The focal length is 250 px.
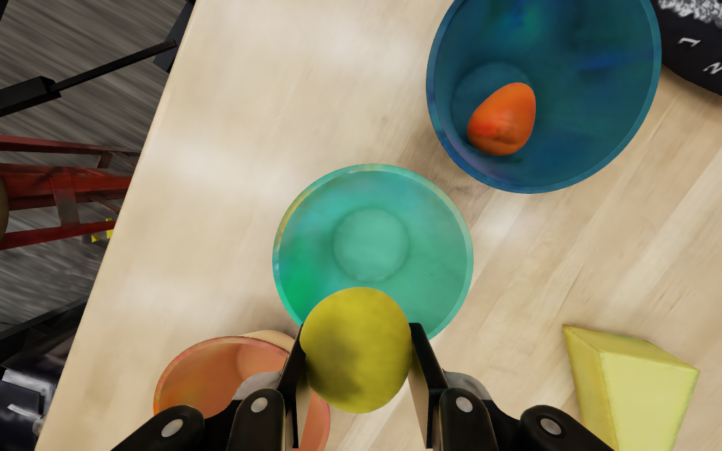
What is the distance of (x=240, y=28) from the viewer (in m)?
0.18

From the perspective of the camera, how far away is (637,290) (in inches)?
8.28

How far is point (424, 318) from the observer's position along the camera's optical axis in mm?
168

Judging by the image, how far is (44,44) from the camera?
3.665 feet

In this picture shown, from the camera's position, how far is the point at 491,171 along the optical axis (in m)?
0.15

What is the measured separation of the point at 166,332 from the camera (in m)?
0.23

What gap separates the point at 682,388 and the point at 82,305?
1.68 meters

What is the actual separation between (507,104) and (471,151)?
35 mm

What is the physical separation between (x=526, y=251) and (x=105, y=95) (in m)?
1.72

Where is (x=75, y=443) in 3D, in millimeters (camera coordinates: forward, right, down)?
(248, -280, 213)

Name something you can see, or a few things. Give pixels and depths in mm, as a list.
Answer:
- orange toy (491, 118): 150 mm
- stool (37, 182): 635 mm
- yellow lemon (374, 359): 84 mm

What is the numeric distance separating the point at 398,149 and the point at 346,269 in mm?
104

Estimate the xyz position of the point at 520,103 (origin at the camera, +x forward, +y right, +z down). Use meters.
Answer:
(0.148, 0.093, -0.071)

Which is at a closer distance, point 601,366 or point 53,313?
point 601,366

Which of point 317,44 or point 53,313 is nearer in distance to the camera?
point 317,44

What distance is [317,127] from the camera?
19.4 cm

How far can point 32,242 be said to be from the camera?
702mm

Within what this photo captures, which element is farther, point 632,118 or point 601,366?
point 601,366
